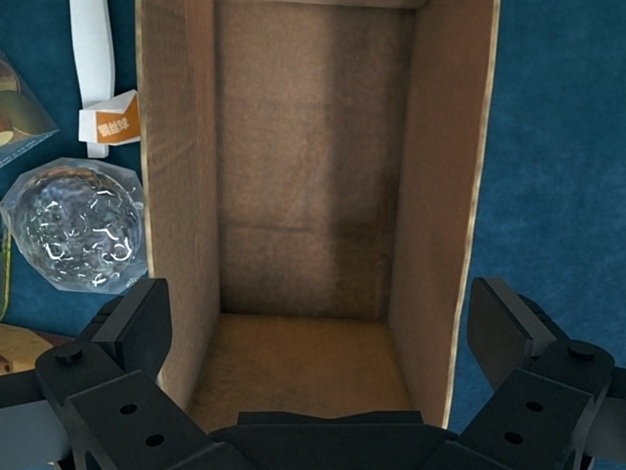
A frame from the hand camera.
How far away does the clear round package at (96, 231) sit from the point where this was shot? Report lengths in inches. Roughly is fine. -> The camera is 13 in from the clear round package at (96, 231).
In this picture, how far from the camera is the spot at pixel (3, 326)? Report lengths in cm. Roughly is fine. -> The camera is 40 cm from the spot at pixel (3, 326).
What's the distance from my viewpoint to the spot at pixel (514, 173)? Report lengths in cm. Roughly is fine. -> Roughly 37 cm.
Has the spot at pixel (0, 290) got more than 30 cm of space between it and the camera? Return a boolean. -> True
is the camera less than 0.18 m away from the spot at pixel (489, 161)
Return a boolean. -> False
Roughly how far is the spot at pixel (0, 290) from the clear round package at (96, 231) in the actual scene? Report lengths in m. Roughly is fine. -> Roughly 0.12 m in a straight line.
